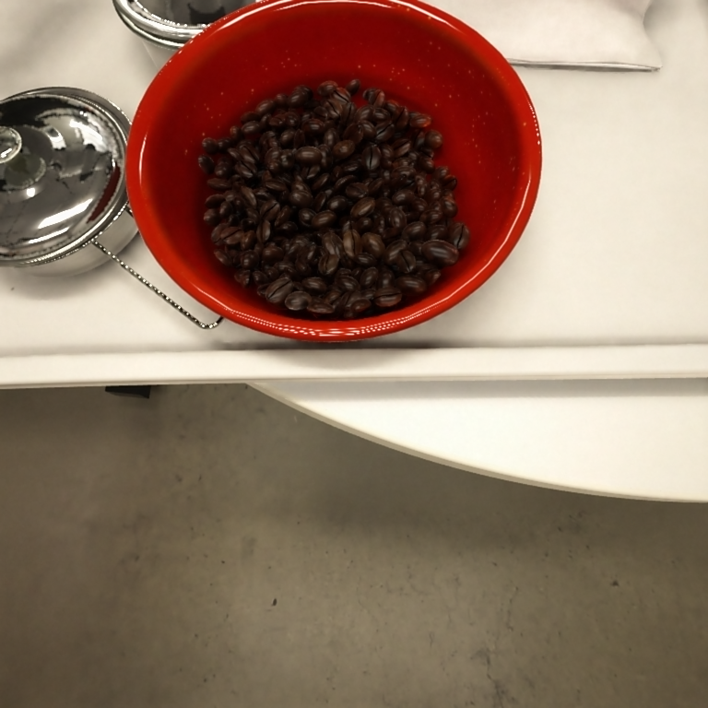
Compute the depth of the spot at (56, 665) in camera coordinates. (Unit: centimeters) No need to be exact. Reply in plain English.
86 cm or so.
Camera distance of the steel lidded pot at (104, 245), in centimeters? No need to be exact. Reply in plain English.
It's roughly 23 cm from the lens.
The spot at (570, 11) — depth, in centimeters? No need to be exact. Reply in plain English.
25 cm.
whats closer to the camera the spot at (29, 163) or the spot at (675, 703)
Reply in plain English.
The spot at (29, 163), I think.
